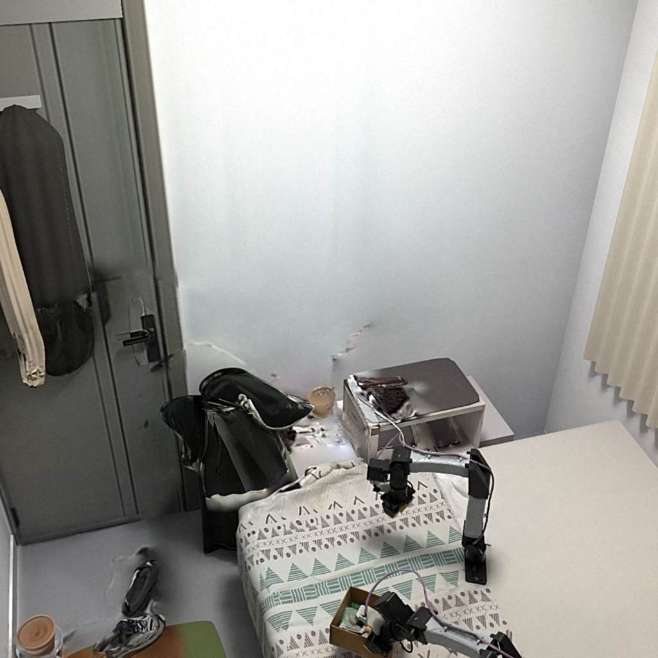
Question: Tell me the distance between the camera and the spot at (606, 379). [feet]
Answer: 11.0 ft

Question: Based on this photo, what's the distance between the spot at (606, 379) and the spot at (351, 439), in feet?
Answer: 3.6 ft

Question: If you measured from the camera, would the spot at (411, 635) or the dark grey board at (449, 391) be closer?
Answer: the spot at (411, 635)

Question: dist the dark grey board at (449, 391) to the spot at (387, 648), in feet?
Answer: 3.7 ft

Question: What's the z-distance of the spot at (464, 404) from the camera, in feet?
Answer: 9.8 ft

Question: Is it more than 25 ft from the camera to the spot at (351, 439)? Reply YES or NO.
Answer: NO

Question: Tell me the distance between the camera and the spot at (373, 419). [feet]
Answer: 9.6 ft

